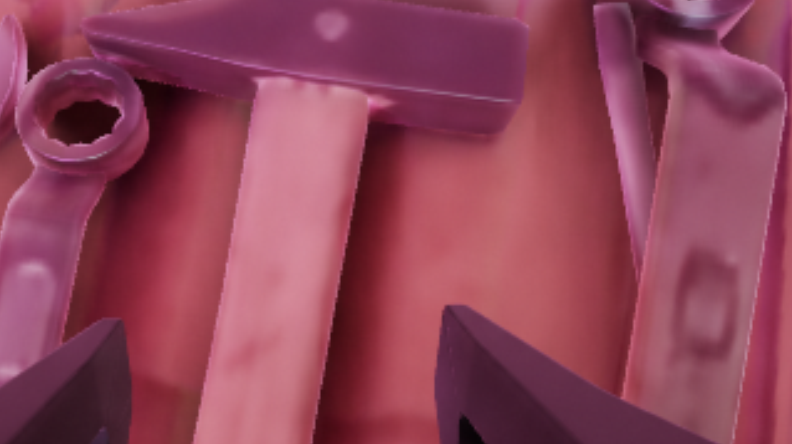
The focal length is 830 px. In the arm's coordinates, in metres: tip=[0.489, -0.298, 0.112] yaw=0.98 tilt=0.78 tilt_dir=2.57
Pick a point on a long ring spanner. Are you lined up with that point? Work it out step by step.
Long ring spanner: pixel (703, 301)
Where the gripper would land, going straight down: (285, 378)
Offset right in the picture ≈ 0.065 m
Offset up in the picture ≈ 0.010 m
Picture right, in the arm's axes = (cos(yaw), sin(yaw)) = (cos(0.98), sin(0.98)) = (0.557, 0.830)
Picture up, in the arm's axes = (-sin(yaw), cos(yaw)) = (-0.830, 0.557)
Move = offset right * picture right + offset up * picture up = 0.065 * (0.557, 0.830) + 0.010 * (-0.830, 0.557) = (0.028, 0.060) m
Goal = tip + move = (0.489, -0.298) + (0.028, 0.060) = (0.517, -0.238) m
Distance to move = sqrt(0.028^2 + 0.060^2) = 0.066 m
Lined up (within 0.02 m)? 0.066 >= 0.02, so no
